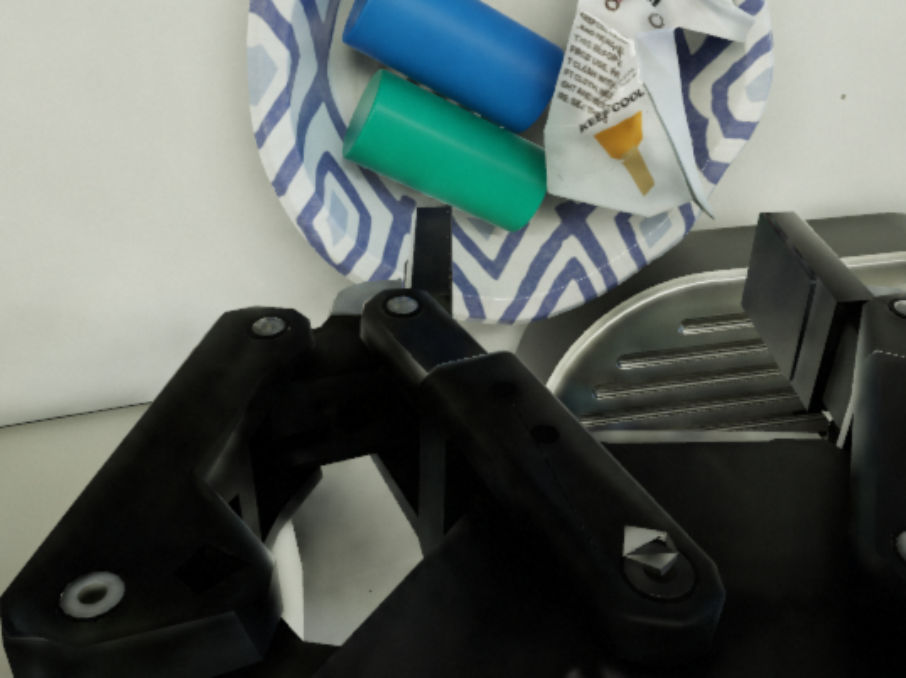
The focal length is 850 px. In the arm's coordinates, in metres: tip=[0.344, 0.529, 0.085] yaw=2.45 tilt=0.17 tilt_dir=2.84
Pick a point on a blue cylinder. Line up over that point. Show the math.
Blue cylinder: pixel (503, 85)
Where the gripper would land: (487, 121)
Gap right in the picture ~ 0.001 m
Gap up in the picture ~ 0.014 m
Picture right, in the arm's axes = (cos(yaw), sin(yaw)) = (cos(2.45), sin(2.45)) = (-0.770, 0.638)
Picture up, in the arm's axes = (-sin(yaw), cos(yaw)) = (-0.638, -0.770)
Move = gap right * picture right + gap up * picture up = 0.001 * (-0.770, 0.638) + 0.014 * (-0.638, -0.770) = (-0.010, -0.010) m
New position = tip + move = (0.344, 0.529) + (-0.010, -0.010) = (0.334, 0.519) m
Length of the move = sqrt((-0.010)**2 + (-0.010)**2) = 0.014 m
Lined up before moving (within 0.02 m)? 0.014 < 0.02, so yes
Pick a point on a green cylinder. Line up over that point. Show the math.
Green cylinder: pixel (456, 174)
Where the gripper would land: (487, 121)
Gap right in the picture ~ -0.012 m
Gap up in the picture ~ -0.012 m
Picture right, in the arm's axes = (cos(yaw), sin(yaw)) = (cos(2.45), sin(2.45)) = (-0.770, 0.638)
Picture up, in the arm's axes = (-sin(yaw), cos(yaw)) = (-0.638, -0.770)
Move = gap right * picture right + gap up * picture up = -0.012 * (-0.770, 0.638) + (-0.012) * (-0.638, -0.770) = (0.017, 0.002) m
New position = tip + move = (0.344, 0.529) + (0.017, 0.002) = (0.361, 0.531) m
Length of the move = sqrt(0.017**2 + 0.002**2) = 0.017 m
Lined up before moving (within 0.02 m)? 0.017 < 0.02, so yes
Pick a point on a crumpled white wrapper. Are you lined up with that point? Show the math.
Crumpled white wrapper: pixel (625, 98)
Where the gripper would land: (487, 121)
Gap right in the picture ~ 0.031 m
Gap up in the picture ~ 0.015 m
Picture right, in the arm's axes = (cos(yaw), sin(yaw)) = (cos(2.45), sin(2.45)) = (-0.770, 0.638)
Picture up, in the arm's axes = (-sin(yaw), cos(yaw)) = (-0.638, -0.770)
Move = gap right * picture right + gap up * picture up = 0.031 * (-0.770, 0.638) + 0.015 * (-0.638, -0.770) = (-0.033, 0.008) m
New position = tip + move = (0.344, 0.529) + (-0.033, 0.008) = (0.311, 0.537) m
Length of the move = sqrt((-0.033)**2 + 0.008**2) = 0.034 m
Lined up (within 0.02 m)? 0.034 >= 0.02, so no
